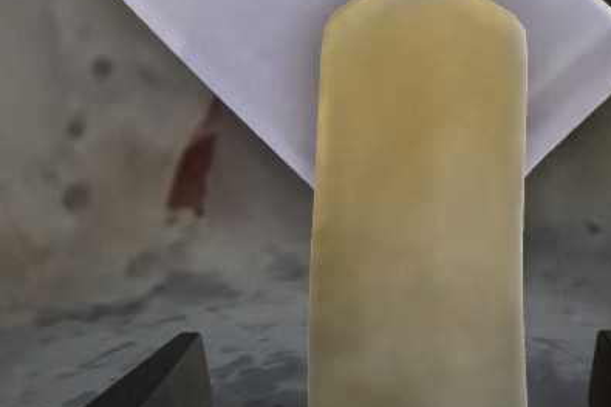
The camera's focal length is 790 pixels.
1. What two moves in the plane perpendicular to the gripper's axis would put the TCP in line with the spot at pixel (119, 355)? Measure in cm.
7.6 cm left; 6.4 cm down
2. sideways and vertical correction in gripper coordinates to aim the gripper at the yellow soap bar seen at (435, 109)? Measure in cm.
0.6 cm right; 2.6 cm up
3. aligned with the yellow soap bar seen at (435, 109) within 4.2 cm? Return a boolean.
true
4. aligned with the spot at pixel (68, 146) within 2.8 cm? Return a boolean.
false
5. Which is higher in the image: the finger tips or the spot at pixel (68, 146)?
the spot at pixel (68, 146)
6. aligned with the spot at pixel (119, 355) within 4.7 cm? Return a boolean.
false
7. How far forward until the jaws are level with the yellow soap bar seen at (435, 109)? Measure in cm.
3.4 cm
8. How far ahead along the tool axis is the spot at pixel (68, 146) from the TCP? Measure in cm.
5.5 cm
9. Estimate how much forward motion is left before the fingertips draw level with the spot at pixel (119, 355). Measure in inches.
2.8 in
